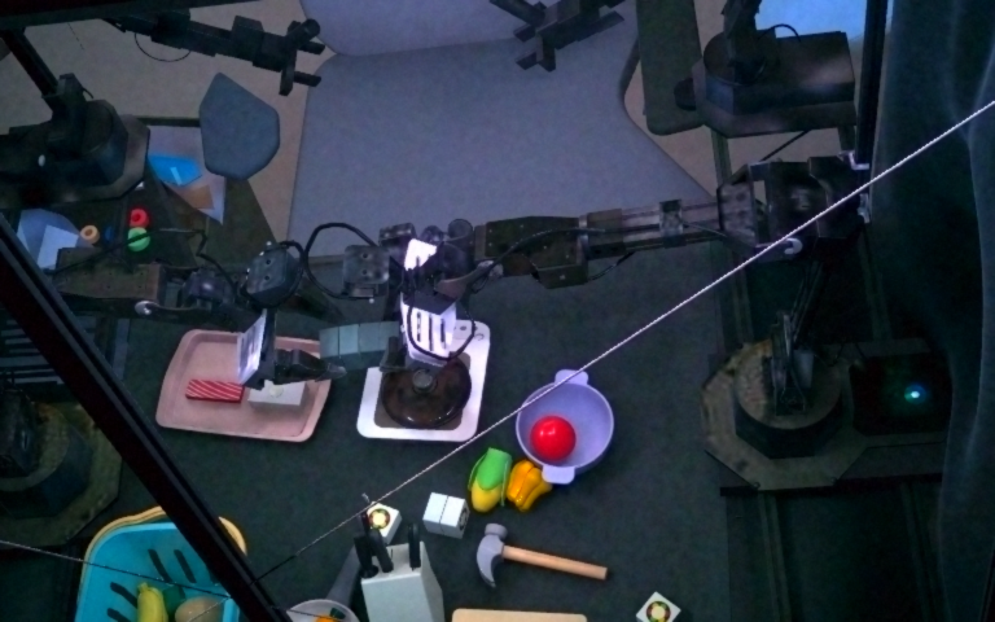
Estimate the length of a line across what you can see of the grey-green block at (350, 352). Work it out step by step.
Real size ≈ 5.0 cm
Edges: (347, 325), (353, 369)
Size in pixels = √((353 − 347)² + (369 − 325)²) = 44 px
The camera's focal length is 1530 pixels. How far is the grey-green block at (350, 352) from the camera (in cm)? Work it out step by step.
Distance = focal length × real size ÷ size in pixels = 1530 × 5.0 ÷ 44 = 173.9 cm
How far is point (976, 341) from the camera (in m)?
1.66
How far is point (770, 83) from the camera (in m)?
2.07
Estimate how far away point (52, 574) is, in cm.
192.4
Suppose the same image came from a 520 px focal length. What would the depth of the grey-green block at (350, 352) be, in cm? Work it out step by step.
Distance = focal length × real size ÷ size in pixels = 520 × 5.0 ÷ 44 = 59.1 cm
